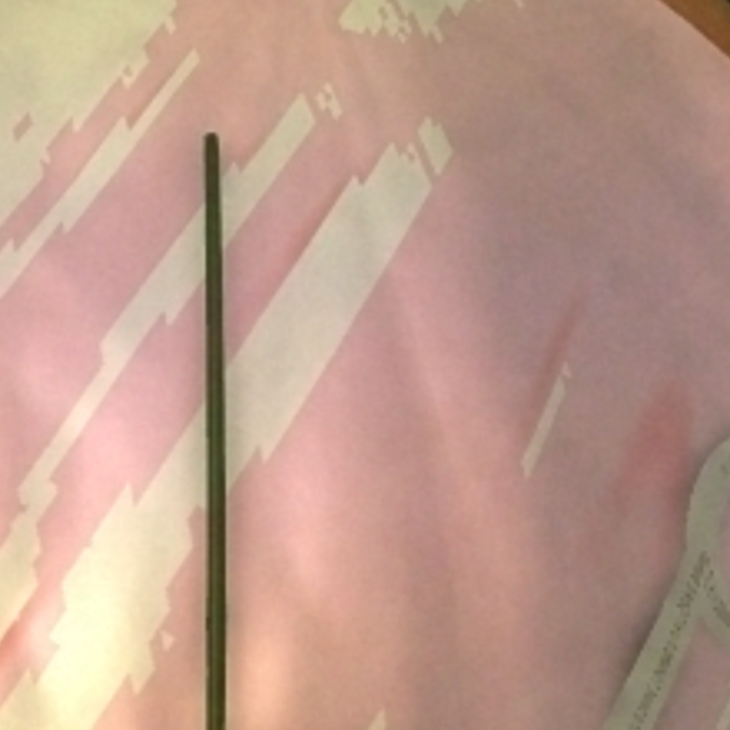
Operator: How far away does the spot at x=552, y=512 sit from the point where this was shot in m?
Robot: 0.197 m.
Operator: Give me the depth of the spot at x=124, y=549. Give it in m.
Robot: 0.166 m.
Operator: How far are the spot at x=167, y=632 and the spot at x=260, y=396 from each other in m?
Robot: 0.069 m.
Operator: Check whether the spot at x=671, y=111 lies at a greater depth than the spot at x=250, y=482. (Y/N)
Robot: Y.
